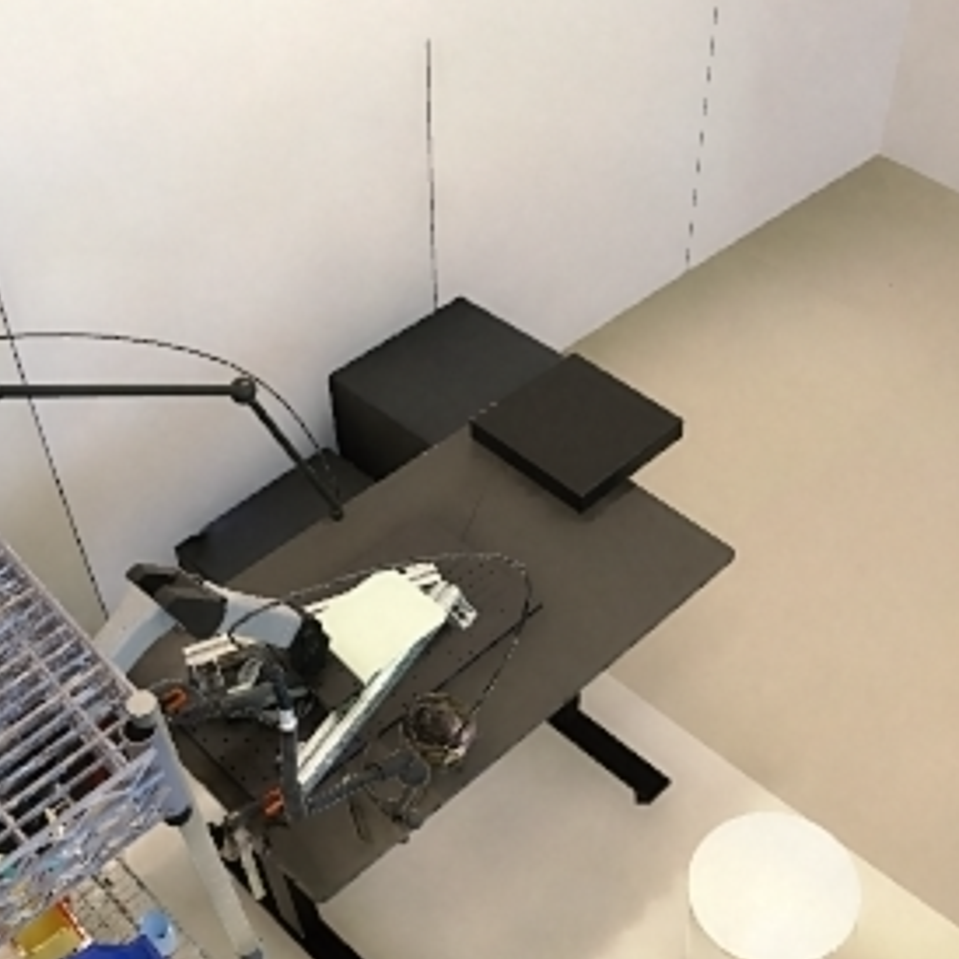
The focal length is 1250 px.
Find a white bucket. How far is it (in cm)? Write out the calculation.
Position in the image: (740, 894)
Edge pixels: (690, 911), (857, 911)
Span in pixels = 857 − 690 = 167 px
Actual span ≈ 31.7 cm
Depth = focal length × actual span / span in pixels = 1250 × 31.7 / 167 = 237.3 cm
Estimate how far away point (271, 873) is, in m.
2.24
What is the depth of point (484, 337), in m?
3.17
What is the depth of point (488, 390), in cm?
303.1
